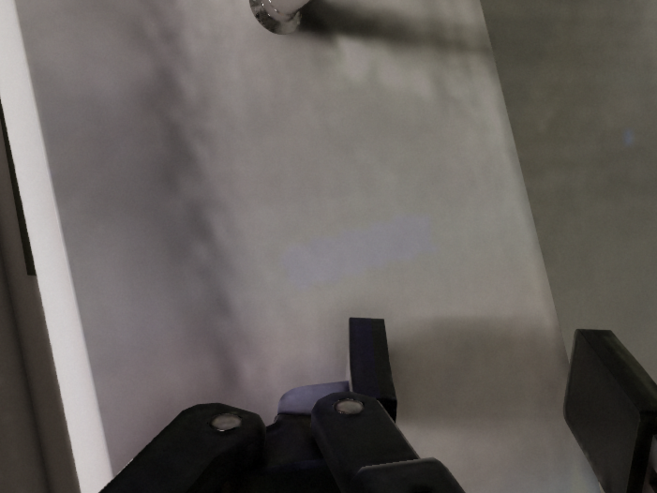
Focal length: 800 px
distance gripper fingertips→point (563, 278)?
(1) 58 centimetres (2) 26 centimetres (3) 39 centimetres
(2)
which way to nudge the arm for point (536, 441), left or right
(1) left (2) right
(2)
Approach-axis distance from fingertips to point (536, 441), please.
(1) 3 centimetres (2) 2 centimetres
(2)
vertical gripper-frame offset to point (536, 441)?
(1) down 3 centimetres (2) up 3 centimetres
(1)
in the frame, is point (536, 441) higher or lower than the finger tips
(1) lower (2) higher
(1)
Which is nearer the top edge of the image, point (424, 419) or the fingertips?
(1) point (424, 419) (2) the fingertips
(2)
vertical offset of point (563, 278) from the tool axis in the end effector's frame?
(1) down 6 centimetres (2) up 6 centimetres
(1)
